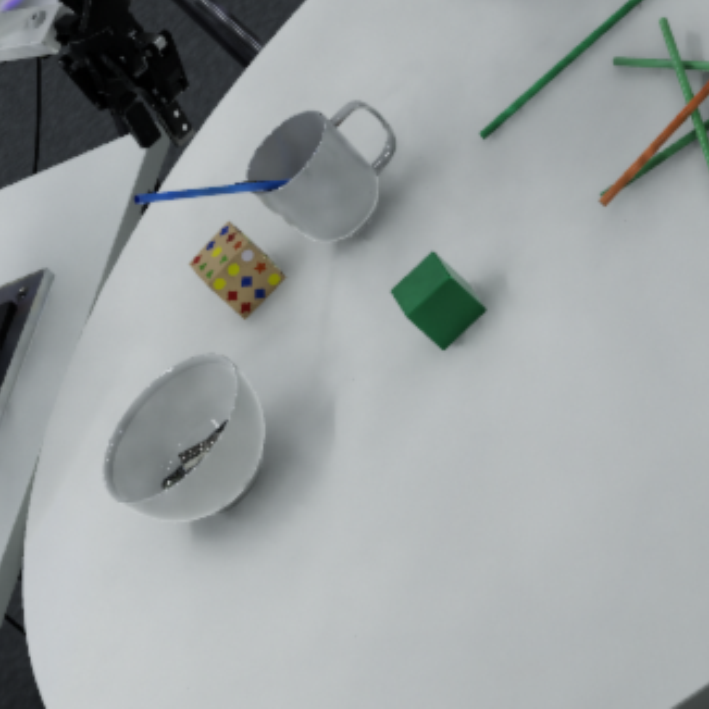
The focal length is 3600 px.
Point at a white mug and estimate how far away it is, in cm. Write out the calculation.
Location: (333, 179)
Opposite edges: (285, 221), (371, 106)
Size in pixels = √((371 - 285)² + (221 - 106)²) = 144 px
Actual size ≈ 12.5 cm
Distance from the camera = focal length · actual size / size in pixels = 3600 · 12.5 / 144 = 312.5 cm
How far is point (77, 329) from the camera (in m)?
3.434
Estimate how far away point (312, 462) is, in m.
3.002
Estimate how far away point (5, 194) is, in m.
3.721
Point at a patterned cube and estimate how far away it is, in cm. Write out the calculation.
Location: (222, 270)
Opposite edges: (209, 242), (265, 298)
Size in pixels = √((265 - 209)² + (298 - 242)²) = 79 px
Actual size ≈ 7.2 cm
Distance from the camera = focal length · actual size / size in pixels = 3600 · 7.2 / 79 = 328.1 cm
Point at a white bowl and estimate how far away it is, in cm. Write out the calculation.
Location: (181, 396)
Opposite edges: (129, 508), (252, 386)
Size in pixels = √((252 - 129)² + (508 - 386)²) = 173 px
Actual size ≈ 14.5 cm
Distance from the camera = focal length · actual size / size in pixels = 3600 · 14.5 / 173 = 301.7 cm
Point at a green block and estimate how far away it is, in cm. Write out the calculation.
Location: (431, 294)
Opposite edges: (409, 272), (467, 330)
Size in pixels = √((467 - 409)² + (330 - 272)²) = 82 px
Actual size ≈ 6.9 cm
Distance from the camera = focal length · actual size / size in pixels = 3600 · 6.9 / 82 = 302.9 cm
